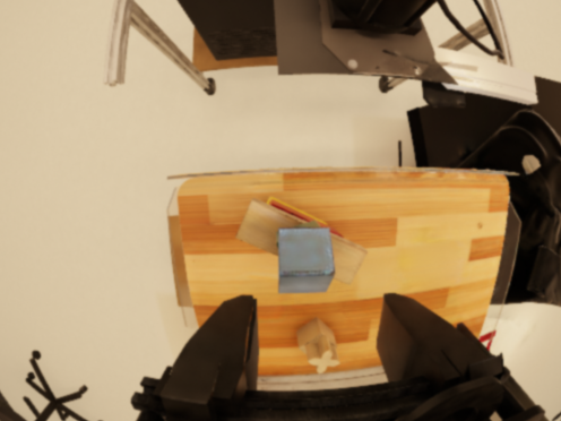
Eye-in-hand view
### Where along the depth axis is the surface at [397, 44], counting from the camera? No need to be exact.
8 in.

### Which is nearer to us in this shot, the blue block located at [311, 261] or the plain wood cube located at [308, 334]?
The blue block.

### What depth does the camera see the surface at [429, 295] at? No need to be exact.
11 in.

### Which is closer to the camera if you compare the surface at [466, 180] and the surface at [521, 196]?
The surface at [466, 180].

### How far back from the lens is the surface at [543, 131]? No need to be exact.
10 in.

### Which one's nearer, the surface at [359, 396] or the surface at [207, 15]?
The surface at [359, 396].

